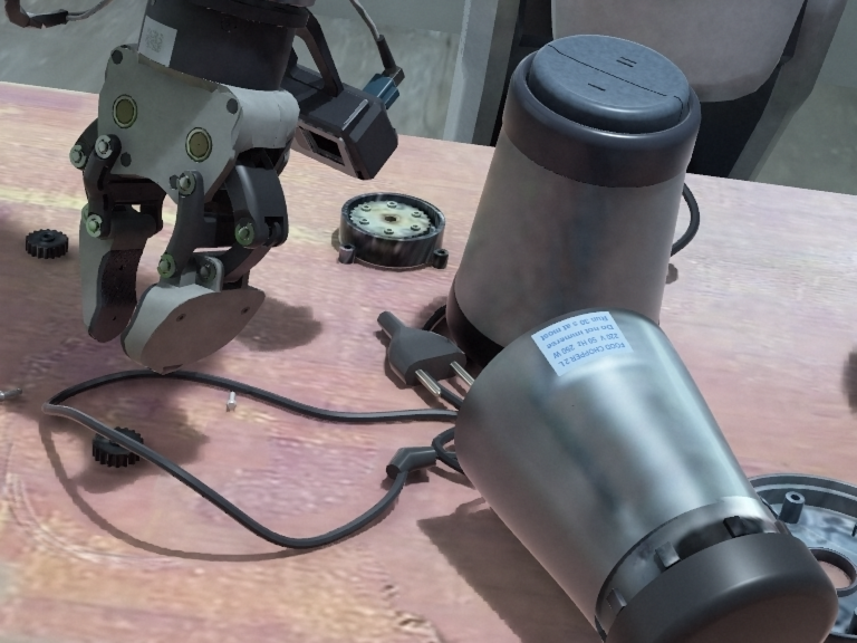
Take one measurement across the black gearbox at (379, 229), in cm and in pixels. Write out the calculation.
Physical span: about 5.5 cm
Endpoints: (339, 228), (443, 231)
Span in the image = sqrt((443 - 339)^2 + (231 - 228)^2) = 104 px
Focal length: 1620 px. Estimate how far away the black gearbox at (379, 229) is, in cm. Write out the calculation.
Distance from the camera = focal length * physical span / span in the image = 1620 * 5.5 / 104 = 85.7 cm
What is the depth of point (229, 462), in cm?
68.2
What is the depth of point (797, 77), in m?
1.086
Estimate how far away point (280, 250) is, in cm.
84.7
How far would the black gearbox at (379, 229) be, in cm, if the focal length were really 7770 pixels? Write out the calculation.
Distance from the camera = focal length * physical span / span in the image = 7770 * 5.5 / 104 = 410.9 cm
